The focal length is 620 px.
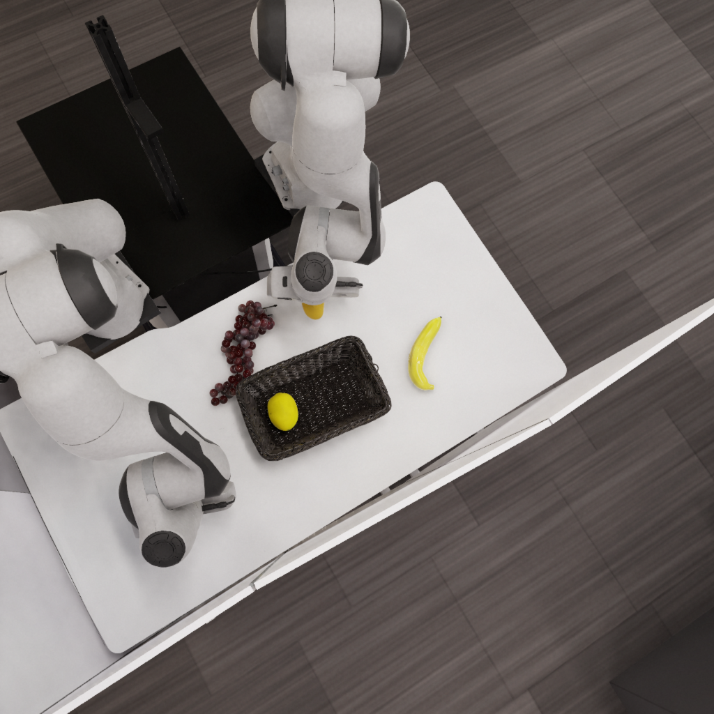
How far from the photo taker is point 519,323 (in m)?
1.499

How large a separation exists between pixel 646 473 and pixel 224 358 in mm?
1564

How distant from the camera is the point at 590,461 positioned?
2.180 metres

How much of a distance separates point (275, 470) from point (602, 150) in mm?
1948

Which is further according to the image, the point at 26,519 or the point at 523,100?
the point at 523,100

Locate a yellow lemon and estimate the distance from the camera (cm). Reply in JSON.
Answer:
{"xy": [284, 415], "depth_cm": 133.9}

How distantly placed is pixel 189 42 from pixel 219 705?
242.7 centimetres

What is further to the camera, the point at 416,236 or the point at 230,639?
the point at 230,639

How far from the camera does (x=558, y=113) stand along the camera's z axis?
8.324 ft

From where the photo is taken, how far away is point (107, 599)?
129.0 cm

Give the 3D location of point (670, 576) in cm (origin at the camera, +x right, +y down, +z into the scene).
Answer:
(105.3, 73.7, 209.7)

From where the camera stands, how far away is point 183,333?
1443mm

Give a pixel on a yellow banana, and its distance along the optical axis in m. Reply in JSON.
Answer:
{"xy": [416, 358], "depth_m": 1.426}

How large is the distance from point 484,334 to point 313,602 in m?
1.087

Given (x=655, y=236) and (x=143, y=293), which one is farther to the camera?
(x=655, y=236)

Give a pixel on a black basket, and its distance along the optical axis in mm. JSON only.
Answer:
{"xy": [272, 380], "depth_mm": 1379}

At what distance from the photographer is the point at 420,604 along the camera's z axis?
6.650ft

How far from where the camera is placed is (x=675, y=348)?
230.7 centimetres

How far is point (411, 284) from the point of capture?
1.508m

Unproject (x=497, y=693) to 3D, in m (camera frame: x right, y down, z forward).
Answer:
(0.444, 1.064, 1.973)
